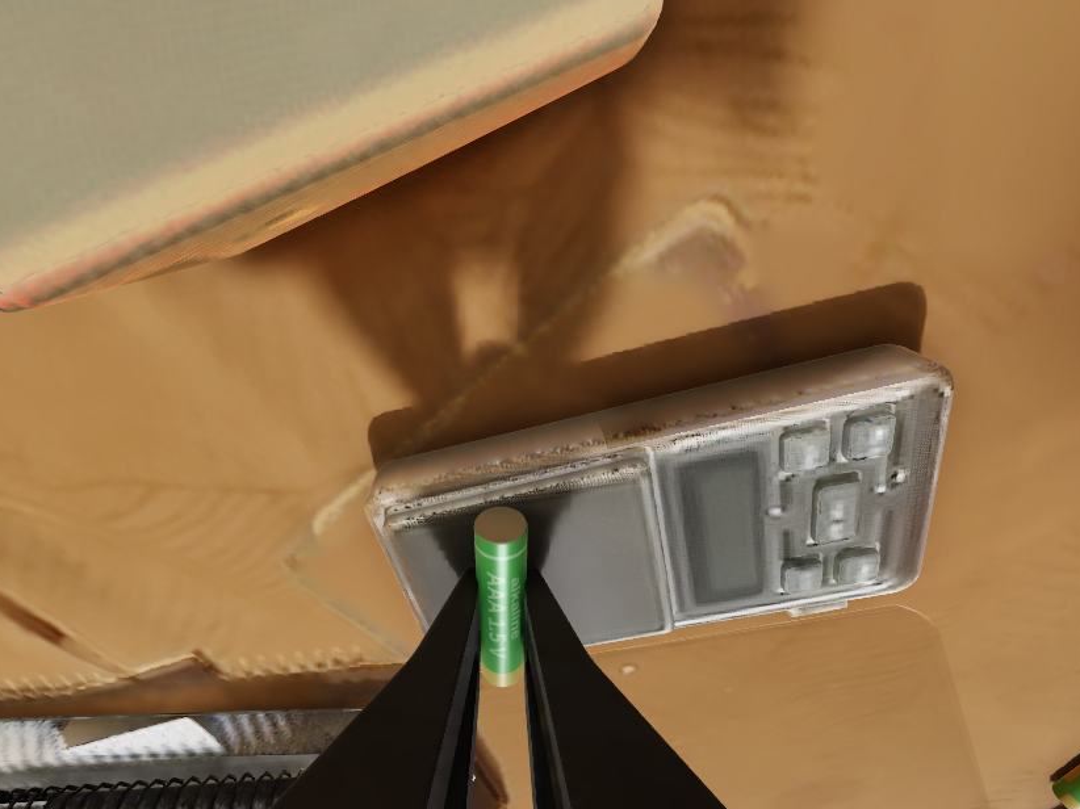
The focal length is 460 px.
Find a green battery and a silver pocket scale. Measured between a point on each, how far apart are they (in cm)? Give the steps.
Green battery: pixel (503, 570), depth ≈ 8.7 cm
Silver pocket scale: pixel (720, 497), depth ≈ 9.9 cm
Gap across the image ≈ 4.8 cm
Depth gap = 9.9 - 8.7 = 1.2 cm
Total distance = √(gap across the image² + depth gap²) = √(4.8² + 1.2²) = 4.9 cm
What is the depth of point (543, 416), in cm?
10.6
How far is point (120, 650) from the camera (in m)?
0.143
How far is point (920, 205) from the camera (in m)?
0.086
